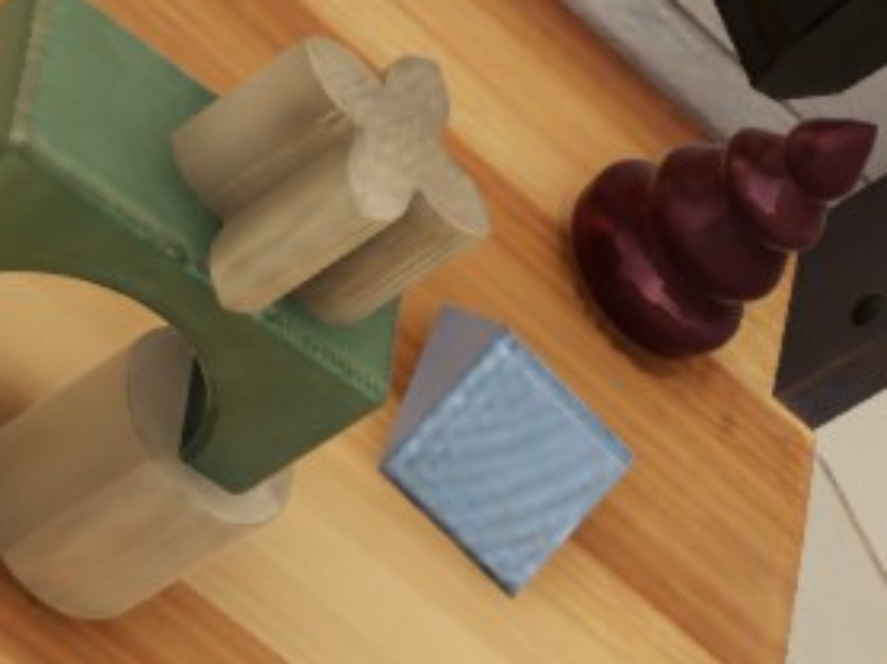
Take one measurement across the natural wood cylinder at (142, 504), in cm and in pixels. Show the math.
True size: about 2.9 cm
Endpoints: (65, 386), (188, 574)
Size in pixels = sqrt((188 - 65)^2 + (574 - 386)^2) = 225 px
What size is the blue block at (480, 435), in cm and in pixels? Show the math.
True size: about 3.3 cm
Endpoints: (415, 370), (573, 529)
Size in pixels = sqrt((573 - 415)^2 + (529 - 370)^2) = 224 px
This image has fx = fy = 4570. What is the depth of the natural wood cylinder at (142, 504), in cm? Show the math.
Distance from the camera = focal length * true size / size in pixels = 4570 * 2.9 / 225 = 58.9 cm
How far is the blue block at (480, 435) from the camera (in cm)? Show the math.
Distance from the camera = focal length * true size / size in pixels = 4570 * 3.3 / 224 = 67.3 cm
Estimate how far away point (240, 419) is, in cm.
56.8
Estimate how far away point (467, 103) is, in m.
0.717
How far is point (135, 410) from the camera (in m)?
0.573
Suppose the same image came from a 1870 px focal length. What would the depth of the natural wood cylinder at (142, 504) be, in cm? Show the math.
Distance from the camera = focal length * true size / size in pixels = 1870 * 2.9 / 225 = 24.1 cm
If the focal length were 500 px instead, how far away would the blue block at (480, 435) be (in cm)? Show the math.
Distance from the camera = focal length * true size / size in pixels = 500 * 3.3 / 224 = 7.4 cm
